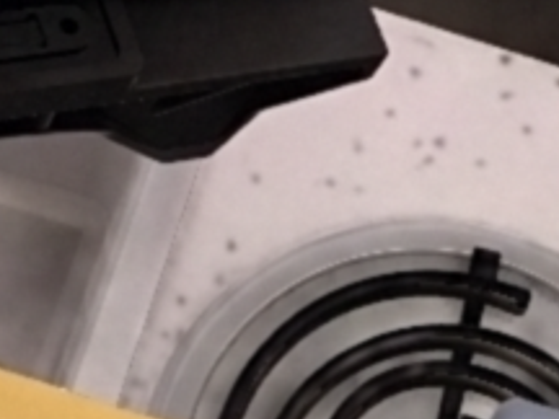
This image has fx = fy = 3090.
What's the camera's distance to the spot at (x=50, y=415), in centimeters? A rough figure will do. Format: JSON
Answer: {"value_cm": 25}
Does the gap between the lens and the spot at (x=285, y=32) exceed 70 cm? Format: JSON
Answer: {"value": false}
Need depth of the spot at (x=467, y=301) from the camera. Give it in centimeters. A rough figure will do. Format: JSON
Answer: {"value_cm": 71}
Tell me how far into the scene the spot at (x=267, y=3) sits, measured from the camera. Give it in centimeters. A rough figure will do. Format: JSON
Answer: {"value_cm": 55}
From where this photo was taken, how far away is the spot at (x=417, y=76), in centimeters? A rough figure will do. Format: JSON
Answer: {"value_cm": 74}
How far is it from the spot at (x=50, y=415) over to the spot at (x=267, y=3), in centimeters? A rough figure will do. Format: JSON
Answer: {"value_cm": 31}
